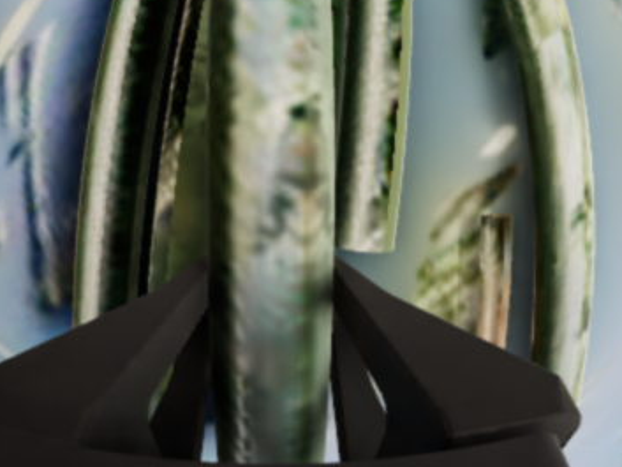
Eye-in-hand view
Checking: how far is the brown stick at pixel (494, 314) from my camera right now?
=> I'd estimate 16cm.
Let me know the depth of the point at (66, 388).
=> 4cm or so.
which one closer to camera, the point at (296, 221) or the point at (134, 293)?
=> The closer one is the point at (296, 221).
Tell me which of the green bamboo stalk at pixel (282, 110) and the point at (339, 164) is more distant from the lens.
=> It would be the point at (339, 164).
Seen from the camera, which is farther off, the point at (231, 370) or the point at (164, 231)?
=> The point at (164, 231) is further.
